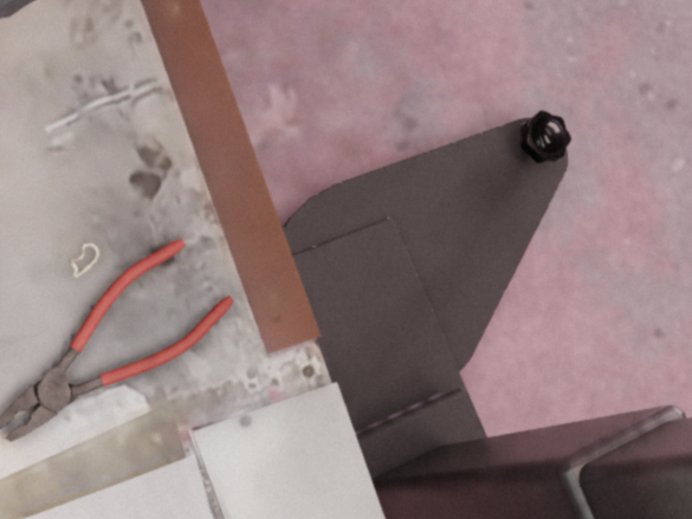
| the red handled pliers @ 57,383 depth estimate | 74.1 cm. |
| the point at 244,348 camera depth | 78.8 cm. |
| the point at 70,232 range from camera | 77.2 cm. |
| distance camera to the point at 172,426 | 76.5 cm. |
| lens-to-point at 485,329 distance | 147.8 cm. |
| depth reading for the point at 330,283 | 142.9 cm. |
| lens-to-point at 134,300 distance | 77.5 cm. |
